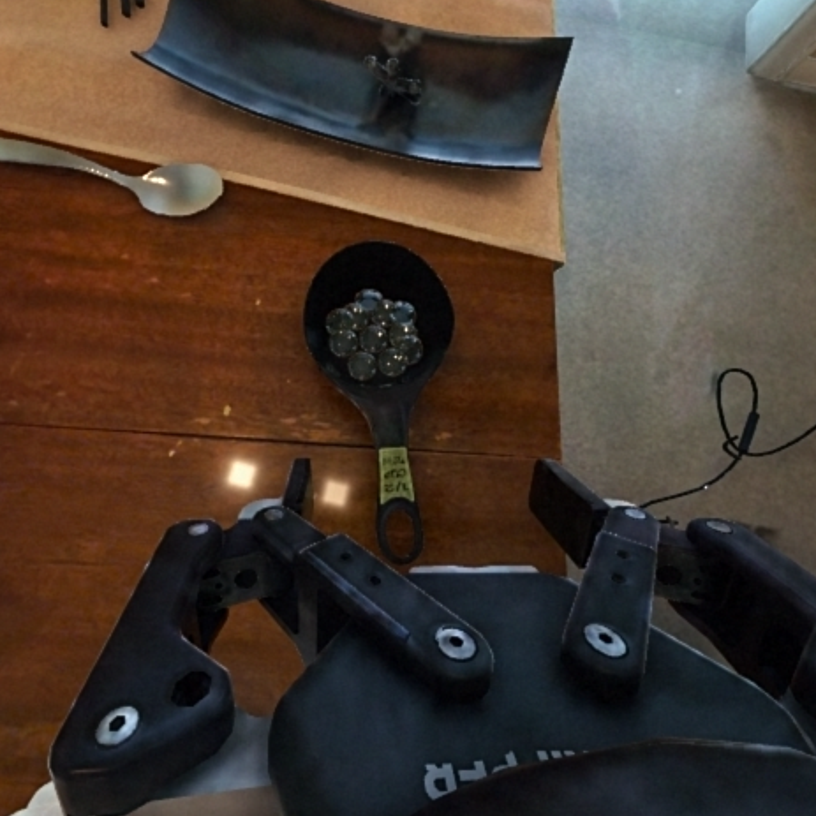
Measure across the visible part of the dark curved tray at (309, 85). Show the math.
Actual size ≈ 25.7 cm
Opposite edges: (167, 10), (549, 115)
Size in pixels = √((549 - 167)² + (115 - 10)²) = 396 px
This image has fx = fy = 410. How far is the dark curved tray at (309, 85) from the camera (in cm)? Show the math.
Depth = focal length · actual size / size in pixels = 410 · 25.7 / 396 = 26.6 cm
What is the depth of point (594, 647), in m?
0.07
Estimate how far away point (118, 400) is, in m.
0.24
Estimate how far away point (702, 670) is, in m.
0.07
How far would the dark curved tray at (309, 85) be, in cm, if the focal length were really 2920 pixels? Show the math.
Depth = focal length · actual size / size in pixels = 2920 · 25.7 / 396 = 189.5 cm
